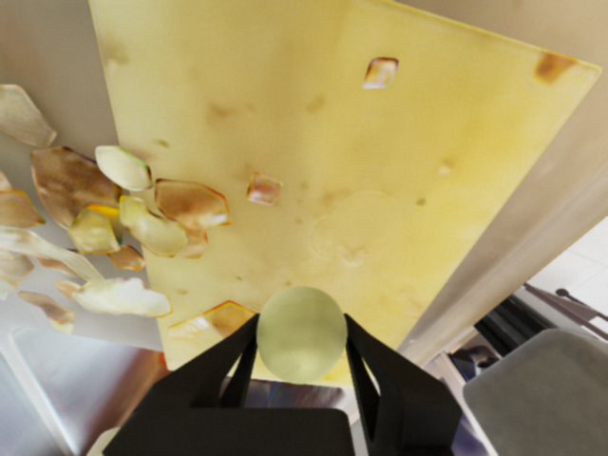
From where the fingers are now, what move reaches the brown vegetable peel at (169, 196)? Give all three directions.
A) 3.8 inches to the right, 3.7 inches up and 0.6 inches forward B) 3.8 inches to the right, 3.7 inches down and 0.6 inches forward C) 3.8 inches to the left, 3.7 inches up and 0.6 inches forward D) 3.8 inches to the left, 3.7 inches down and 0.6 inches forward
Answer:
C)
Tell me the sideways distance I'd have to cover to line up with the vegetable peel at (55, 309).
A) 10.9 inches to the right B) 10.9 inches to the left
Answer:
B)
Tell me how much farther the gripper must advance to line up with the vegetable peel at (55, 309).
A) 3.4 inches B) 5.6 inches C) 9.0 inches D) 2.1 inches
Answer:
D)
